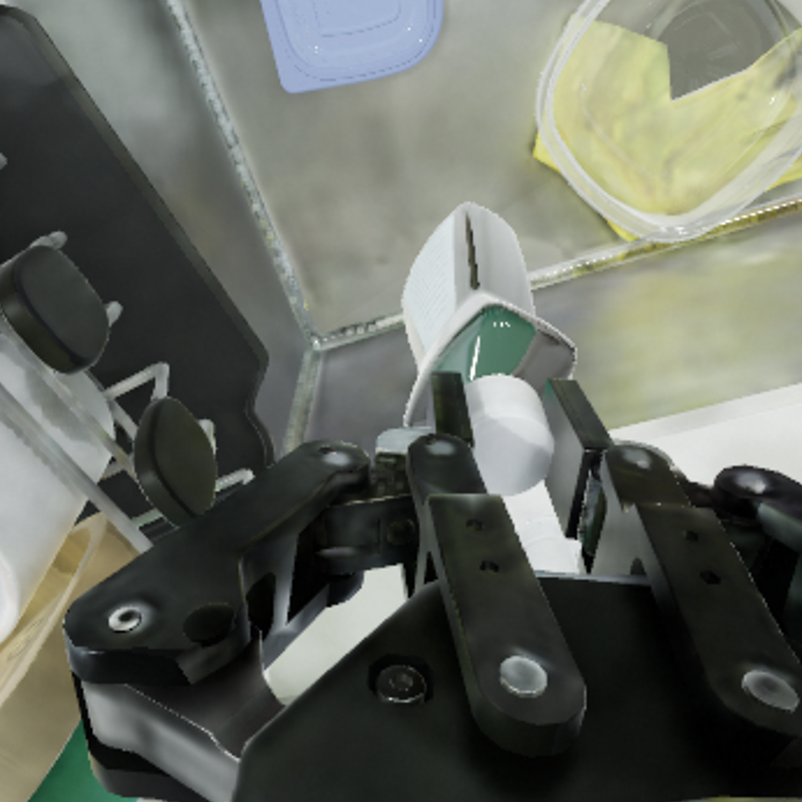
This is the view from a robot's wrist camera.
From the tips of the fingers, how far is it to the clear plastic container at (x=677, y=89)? Approx. 42.6 centimetres
